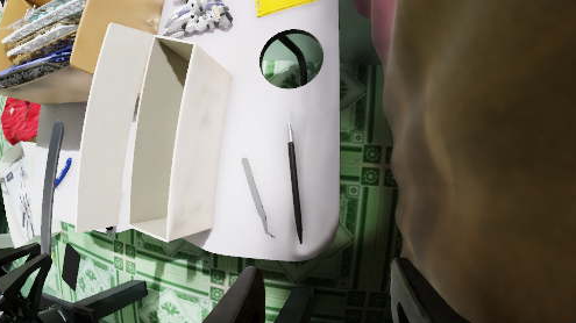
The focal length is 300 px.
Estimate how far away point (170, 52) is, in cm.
31.3
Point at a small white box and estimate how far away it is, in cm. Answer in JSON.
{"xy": [187, 150], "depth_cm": 28.1}
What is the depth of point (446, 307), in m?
0.06
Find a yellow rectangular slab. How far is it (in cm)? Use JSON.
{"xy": [275, 1], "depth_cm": 37.7}
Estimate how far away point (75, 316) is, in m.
0.34
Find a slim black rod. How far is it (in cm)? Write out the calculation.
Pixel: (298, 221)
Endpoints: (287, 111), (300, 243)
Size in the image = sqrt((300 - 287)^2 + (243 - 111)^2) = 133 px
Real size ≈ 15.8 cm
Distance from the camera = focal length * real size / size in the image = 300 * 15.8 / 133 = 35.6 cm
